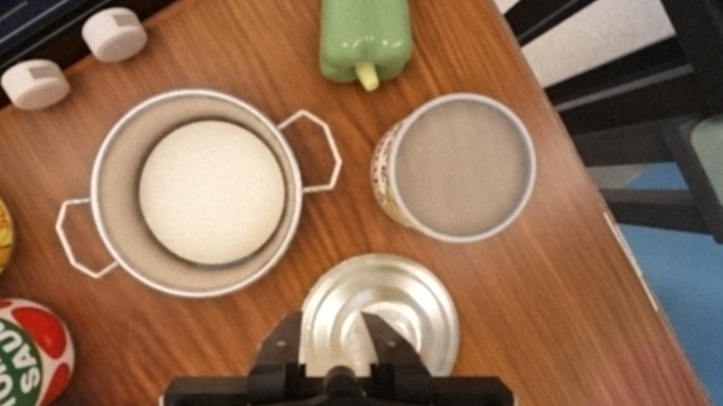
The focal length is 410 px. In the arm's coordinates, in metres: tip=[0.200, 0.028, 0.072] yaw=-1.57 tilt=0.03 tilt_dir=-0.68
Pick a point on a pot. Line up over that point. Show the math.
Pot: pixel (236, 196)
Spot straight below the gripper: (324, 300)
Error right in the picture ~ -0.049 m
Error up in the picture ~ 0.057 m
Picture right, in the arm's axes = (cos(yaw), sin(yaw)) = (cos(-1.57), sin(-1.57)) = (0.001, -1.000)
Picture up, in the arm's axes = (-sin(yaw), cos(yaw)) = (1.000, 0.001)
Move = error right * picture right + error up * picture up = -0.049 * (0.001, -1.000) + 0.057 * (1.000, 0.001) = (0.057, 0.049) m
Goal = tip + move = (0.200, 0.028) + (0.057, 0.049) = (0.257, 0.077) m
Length of the move = sqrt(0.057**2 + 0.049**2) = 0.075 m
Lined up already (within 0.02 m)? 0.075 >= 0.02, so no
